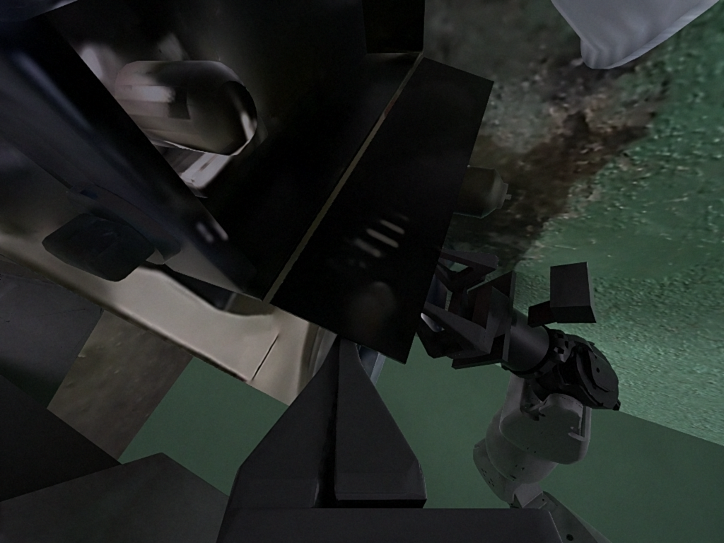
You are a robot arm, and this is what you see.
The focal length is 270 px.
**Depth reading at the point at (147,85)? Answer in centimeters.**
8.6 cm

**Could you tell me how far apart the point at (318,476) and the point at (546,443) really are? Answer in centimeters.**
40.1 cm

**is the point at (20,528) more distant from the lens than the point at (275,258)**
yes

**The point at (307,114) from the point at (277,243), distance? Answer in centimeters.**
11.2 cm

**Which is nearer in depth, the point at (307,114) or the point at (318,476)?**
the point at (318,476)

**Find the distance between the point at (277,243) and the camera. Answer in centimeters.**
13.0 cm

**The point at (546,443) is how far from the camera? Answer in centimeters.**
33.8 cm

